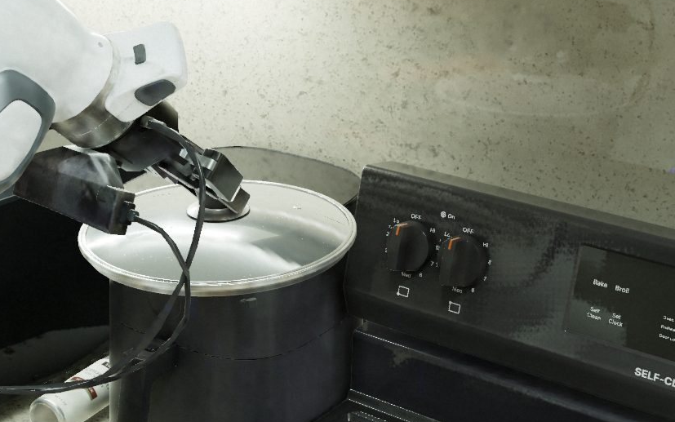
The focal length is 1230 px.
- Determine whether pixel (58, 135) is positioned at a distance of less than 9.4 feet from the camera.
- yes
- Would you say pixel (99, 284) sits under 2.2 feet away from the camera?
- no
- What's the distance to pixel (406, 100) from the camera position?
- 4.7 feet.
